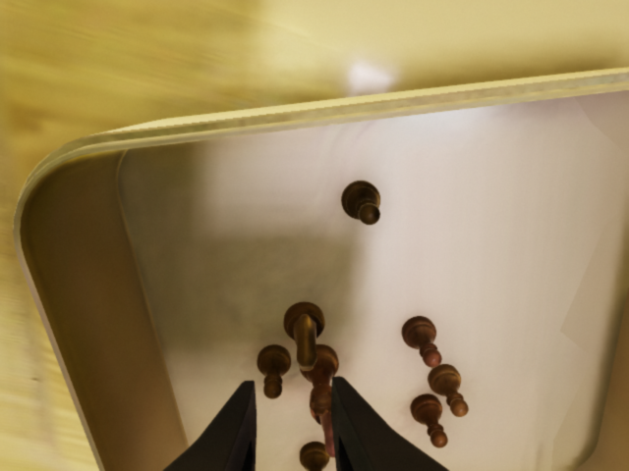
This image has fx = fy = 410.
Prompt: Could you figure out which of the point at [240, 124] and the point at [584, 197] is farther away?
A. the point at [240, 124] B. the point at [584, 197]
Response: B.

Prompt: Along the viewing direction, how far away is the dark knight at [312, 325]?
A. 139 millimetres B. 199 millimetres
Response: A.

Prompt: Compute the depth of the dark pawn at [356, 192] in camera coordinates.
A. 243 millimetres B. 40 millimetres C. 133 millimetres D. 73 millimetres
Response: C.

